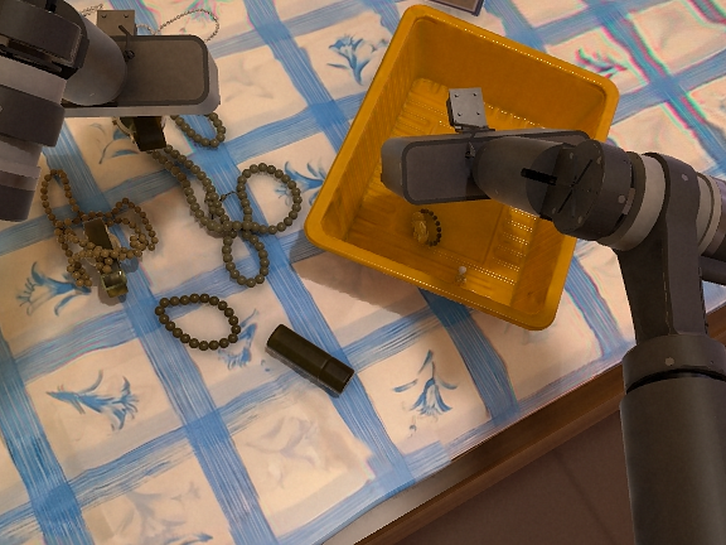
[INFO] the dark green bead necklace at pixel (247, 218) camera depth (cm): 74
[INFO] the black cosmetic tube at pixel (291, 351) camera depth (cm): 68
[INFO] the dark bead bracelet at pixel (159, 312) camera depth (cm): 69
